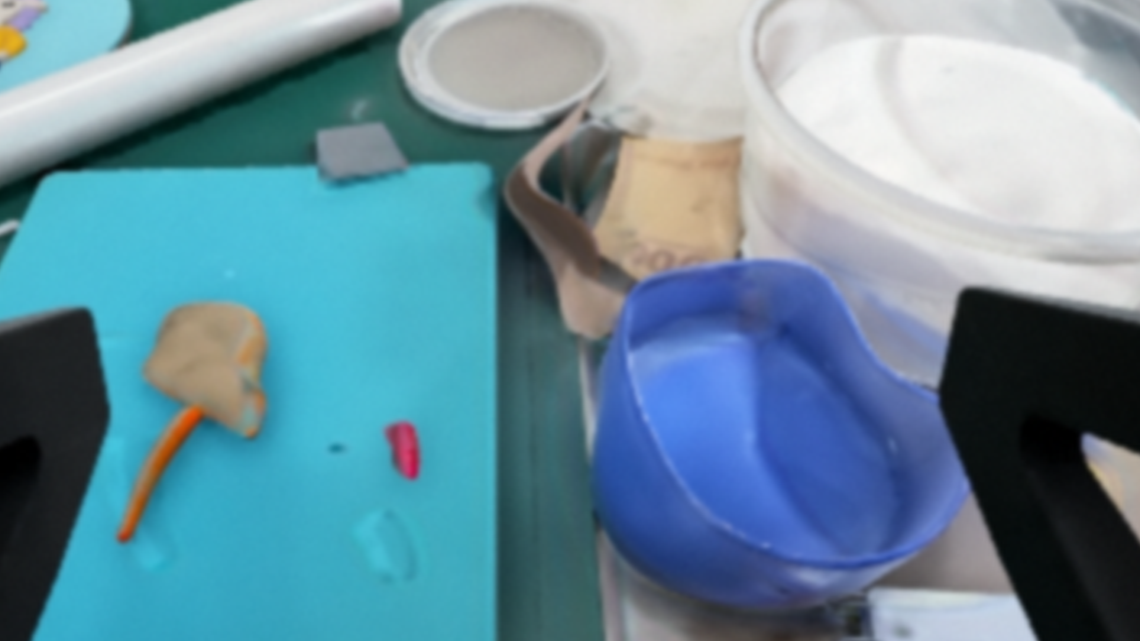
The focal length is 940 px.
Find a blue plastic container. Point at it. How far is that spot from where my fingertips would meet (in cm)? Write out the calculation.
Where the fingertips would meet: at (520, 355), depth ≈ 9.9 cm
Blue plastic container: at (769, 386), depth ≈ 23.4 cm
Ahead = object depth - fingertip depth = 23.4 - 9.9 = 13.5 cm
Right of the fingertips ≈ 6.5 cm
Down from the fingertips ≈ 3.1 cm
Total distance = √(ahead² + right² + down²) = √(13.5² + 6.5² + 3.1²) = 15.3 cm
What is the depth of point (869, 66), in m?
0.272
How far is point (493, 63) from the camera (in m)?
0.324
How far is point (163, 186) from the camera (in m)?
0.273
